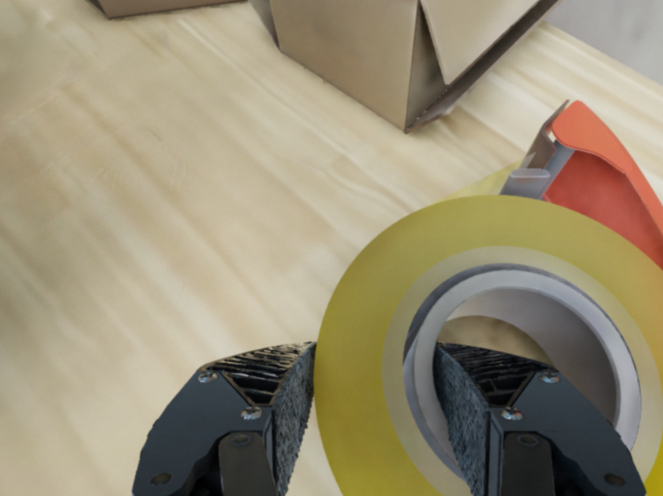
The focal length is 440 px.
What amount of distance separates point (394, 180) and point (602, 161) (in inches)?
4.63

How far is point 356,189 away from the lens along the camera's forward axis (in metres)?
0.269

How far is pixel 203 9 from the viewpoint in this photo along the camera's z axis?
350 mm

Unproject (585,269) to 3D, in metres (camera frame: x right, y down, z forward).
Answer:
(0.091, 0.008, 0.153)

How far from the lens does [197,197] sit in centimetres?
27.5

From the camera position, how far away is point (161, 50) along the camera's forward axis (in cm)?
33.2

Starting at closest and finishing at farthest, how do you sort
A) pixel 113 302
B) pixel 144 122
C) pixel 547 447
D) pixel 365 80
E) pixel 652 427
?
pixel 547 447
pixel 652 427
pixel 113 302
pixel 365 80
pixel 144 122

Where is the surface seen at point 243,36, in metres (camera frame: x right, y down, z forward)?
(-0.064, -0.158, 0.334)

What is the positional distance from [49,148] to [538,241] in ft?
0.986

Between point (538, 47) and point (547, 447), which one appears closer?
point (547, 447)

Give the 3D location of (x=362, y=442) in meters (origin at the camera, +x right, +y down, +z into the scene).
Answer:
(0.010, 0.059, 0.134)

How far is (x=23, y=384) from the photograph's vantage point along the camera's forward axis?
0.234 m

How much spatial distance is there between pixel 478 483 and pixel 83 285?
23.2 centimetres

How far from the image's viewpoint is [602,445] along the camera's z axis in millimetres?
81

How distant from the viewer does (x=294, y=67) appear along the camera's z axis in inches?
12.48

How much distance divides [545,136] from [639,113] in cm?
16.6

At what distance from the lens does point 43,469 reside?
21.6 centimetres

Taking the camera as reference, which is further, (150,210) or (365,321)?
(150,210)

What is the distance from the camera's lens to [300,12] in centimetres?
27.1

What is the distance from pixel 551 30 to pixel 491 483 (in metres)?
0.333

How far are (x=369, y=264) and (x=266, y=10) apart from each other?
9.28 inches

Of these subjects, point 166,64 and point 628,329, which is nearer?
point 628,329

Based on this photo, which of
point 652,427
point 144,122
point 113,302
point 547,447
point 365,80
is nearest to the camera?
point 547,447
